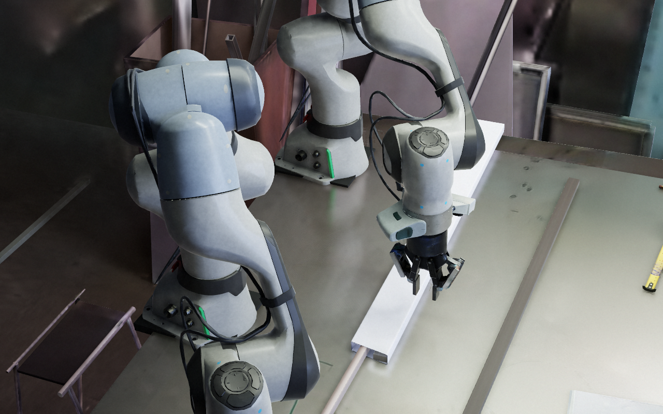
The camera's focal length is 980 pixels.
Question: If you measured from the camera, would the leaning rod near column 494, row 46 or the stool near column 91, row 322 be closer?
Answer: the stool

Question: what is distance of the dark grey bar near column 484, row 389 to the camera
Answer: 5.6 ft

Question: The surface at column 536, row 379 or the surface at column 651, row 189: which one is nearer the camera?
Answer: the surface at column 536, row 379

Question: Measure the stool near column 91, row 322 to the dark grey bar near column 484, row 389, straight line.
Answer: 3.3 ft

